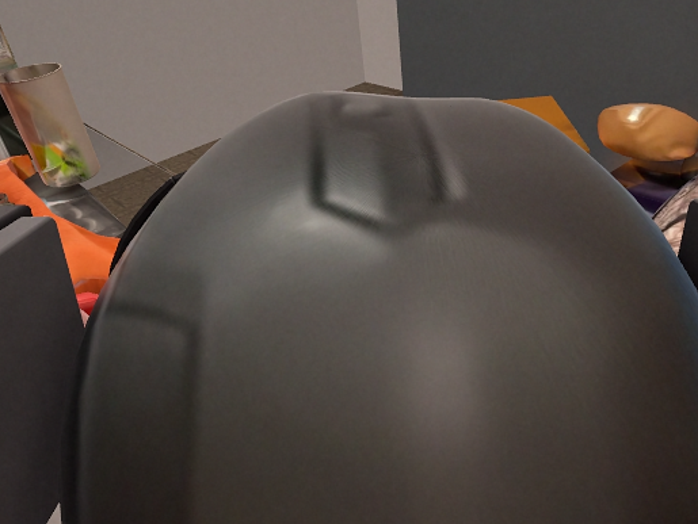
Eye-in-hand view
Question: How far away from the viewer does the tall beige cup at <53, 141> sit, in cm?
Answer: about 72.3 centimeters

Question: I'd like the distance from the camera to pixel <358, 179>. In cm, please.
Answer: about 5.7 centimeters

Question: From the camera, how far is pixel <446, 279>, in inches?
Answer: about 1.8 inches

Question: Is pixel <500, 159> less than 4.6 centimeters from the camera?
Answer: no

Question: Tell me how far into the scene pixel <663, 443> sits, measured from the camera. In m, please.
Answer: about 0.037 meters

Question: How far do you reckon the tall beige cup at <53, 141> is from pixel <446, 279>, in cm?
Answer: about 78.3 centimeters

